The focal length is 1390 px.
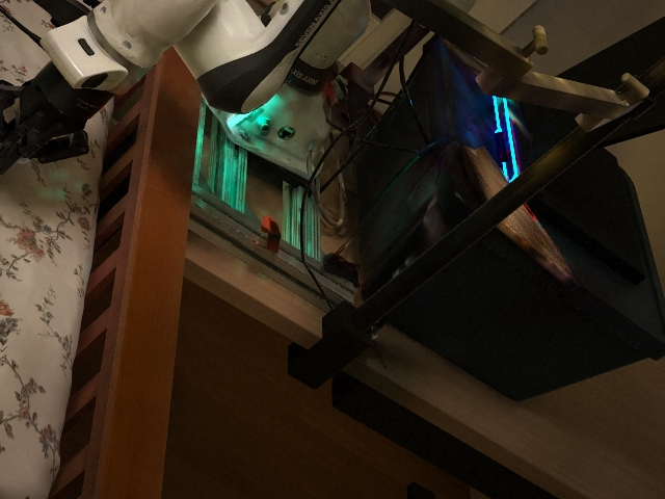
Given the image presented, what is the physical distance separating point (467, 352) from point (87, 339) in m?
0.599

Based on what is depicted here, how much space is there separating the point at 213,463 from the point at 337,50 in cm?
123.8

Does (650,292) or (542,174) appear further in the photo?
(650,292)

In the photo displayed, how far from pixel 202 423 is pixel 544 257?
1250mm

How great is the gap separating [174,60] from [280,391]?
141.1cm

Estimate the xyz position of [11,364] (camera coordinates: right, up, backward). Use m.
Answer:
(-0.334, -0.119, -1.449)

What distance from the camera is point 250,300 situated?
175.7cm

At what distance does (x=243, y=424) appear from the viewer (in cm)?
294.5

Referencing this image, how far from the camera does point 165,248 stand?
5.118ft

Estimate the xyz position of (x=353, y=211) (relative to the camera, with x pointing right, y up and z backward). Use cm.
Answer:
(3.1, 5.6, -205.4)

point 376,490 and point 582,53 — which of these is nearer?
point 582,53

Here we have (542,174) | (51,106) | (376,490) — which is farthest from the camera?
(376,490)

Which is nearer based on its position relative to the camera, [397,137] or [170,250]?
[170,250]

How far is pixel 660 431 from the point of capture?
232.2 centimetres

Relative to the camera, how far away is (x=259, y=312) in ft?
5.810

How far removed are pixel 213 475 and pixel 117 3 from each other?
152.1 centimetres

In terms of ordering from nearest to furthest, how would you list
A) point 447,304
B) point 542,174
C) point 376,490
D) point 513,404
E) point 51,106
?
point 51,106 → point 542,174 → point 447,304 → point 513,404 → point 376,490

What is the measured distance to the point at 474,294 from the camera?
1.868m

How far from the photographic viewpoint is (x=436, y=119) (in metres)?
1.879

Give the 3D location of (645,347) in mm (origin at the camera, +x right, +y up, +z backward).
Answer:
(431, -135, -1916)

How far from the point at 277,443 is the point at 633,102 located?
163.9 centimetres

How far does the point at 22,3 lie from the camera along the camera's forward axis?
185.5cm

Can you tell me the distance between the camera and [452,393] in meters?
1.942
